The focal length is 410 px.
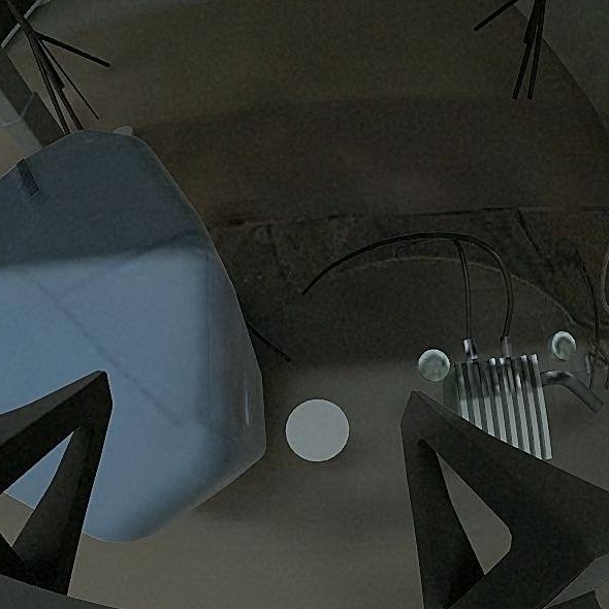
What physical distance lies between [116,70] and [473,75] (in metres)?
1.180

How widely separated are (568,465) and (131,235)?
2.617 feet

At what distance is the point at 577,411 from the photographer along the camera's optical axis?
656 millimetres

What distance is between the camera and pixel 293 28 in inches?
45.56

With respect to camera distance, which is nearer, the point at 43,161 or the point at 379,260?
the point at 43,161

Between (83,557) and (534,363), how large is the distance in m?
0.807

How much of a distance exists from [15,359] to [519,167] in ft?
3.450

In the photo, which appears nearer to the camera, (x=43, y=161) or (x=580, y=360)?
(x=43, y=161)

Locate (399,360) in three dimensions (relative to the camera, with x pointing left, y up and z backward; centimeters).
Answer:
(-17.3, -10.2, -72.2)

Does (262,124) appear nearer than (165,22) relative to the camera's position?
Yes

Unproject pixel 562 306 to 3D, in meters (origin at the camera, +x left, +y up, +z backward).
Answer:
(-0.539, -0.008, -0.739)

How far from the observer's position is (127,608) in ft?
1.834

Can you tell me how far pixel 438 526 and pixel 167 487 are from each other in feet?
0.656

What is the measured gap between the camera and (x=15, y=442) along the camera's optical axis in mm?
60

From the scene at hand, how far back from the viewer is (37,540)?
7.5cm

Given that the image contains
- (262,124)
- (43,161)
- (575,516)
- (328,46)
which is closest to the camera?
(575,516)

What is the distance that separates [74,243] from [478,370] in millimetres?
379

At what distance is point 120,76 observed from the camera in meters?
1.128

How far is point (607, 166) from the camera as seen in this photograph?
0.874 metres

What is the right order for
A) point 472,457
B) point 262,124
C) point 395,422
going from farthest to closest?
point 262,124
point 395,422
point 472,457

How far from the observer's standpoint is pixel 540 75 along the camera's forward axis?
1.023 meters

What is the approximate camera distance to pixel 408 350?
2.390ft

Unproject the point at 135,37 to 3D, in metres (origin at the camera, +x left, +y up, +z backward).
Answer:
(0.632, 1.025, -1.234)
